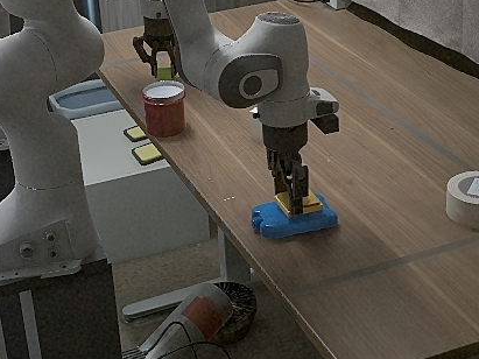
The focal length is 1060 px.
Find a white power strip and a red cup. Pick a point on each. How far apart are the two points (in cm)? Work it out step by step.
White power strip: at (336, 1), depth ≈ 277.2 cm
Red cup: at (166, 113), depth ≈ 215.2 cm
Difference across the image ≈ 52.9 cm
Depth difference = 277.2 − 215.2 = 62.0 cm
Straight-line distance = √(difference across the image² + depth difference²) = √(52.9² + 62.0²) = 81.5 cm
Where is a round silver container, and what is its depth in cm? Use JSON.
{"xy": [163, 94], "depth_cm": 217.5}
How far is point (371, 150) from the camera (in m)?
2.066
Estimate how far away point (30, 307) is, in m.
1.786
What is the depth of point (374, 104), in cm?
225.5
